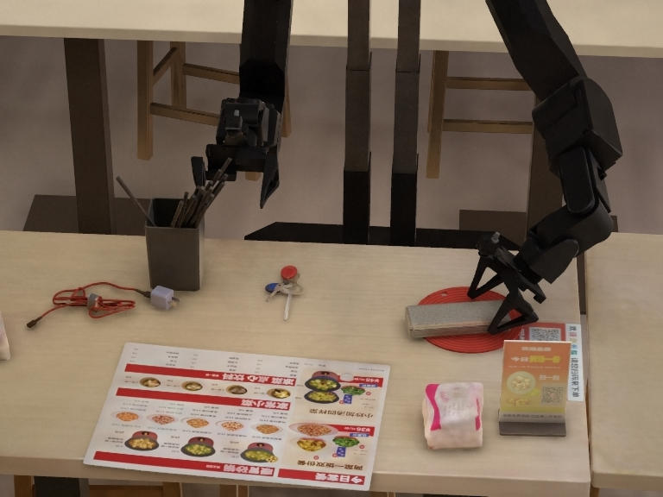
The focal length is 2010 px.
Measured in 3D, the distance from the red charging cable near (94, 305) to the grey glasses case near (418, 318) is 1.7 feet.
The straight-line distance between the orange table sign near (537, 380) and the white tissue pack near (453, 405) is 0.4 feet.
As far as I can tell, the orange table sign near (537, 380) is 9.8 feet from the camera.
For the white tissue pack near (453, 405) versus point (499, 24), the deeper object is point (499, 24).
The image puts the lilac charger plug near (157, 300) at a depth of 10.7 feet.
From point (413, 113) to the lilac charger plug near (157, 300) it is 2.6 feet.
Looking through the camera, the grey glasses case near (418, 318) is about 10.5 feet away.
